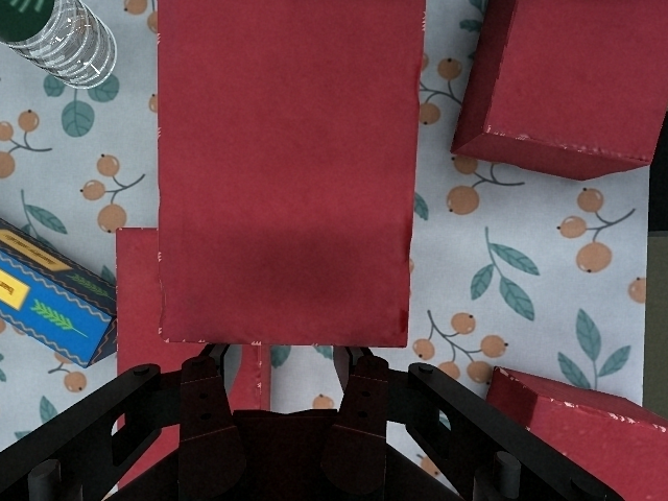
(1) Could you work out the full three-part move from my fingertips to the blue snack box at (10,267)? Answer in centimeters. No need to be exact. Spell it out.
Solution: left: twenty-two centimetres, up: three centimetres, forward: eight centimetres
